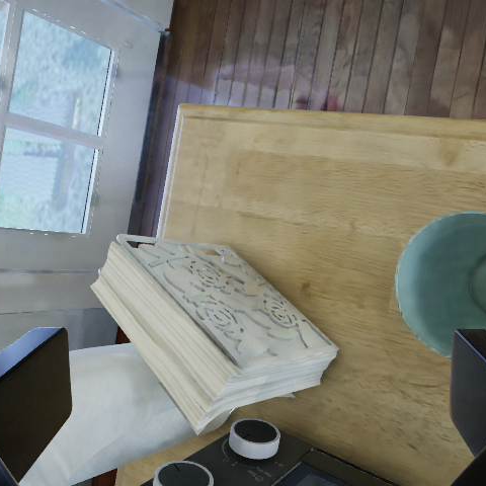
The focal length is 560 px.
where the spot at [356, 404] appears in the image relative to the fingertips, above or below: below
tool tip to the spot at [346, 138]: 40.3 cm
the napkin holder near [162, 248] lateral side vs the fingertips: left
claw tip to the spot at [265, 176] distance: 43.2 cm
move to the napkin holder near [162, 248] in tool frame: 9.5 cm to the left, 3.7 cm down and 33.5 cm forward
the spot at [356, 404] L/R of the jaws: right
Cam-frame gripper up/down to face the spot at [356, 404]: down
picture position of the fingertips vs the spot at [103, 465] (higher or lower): higher
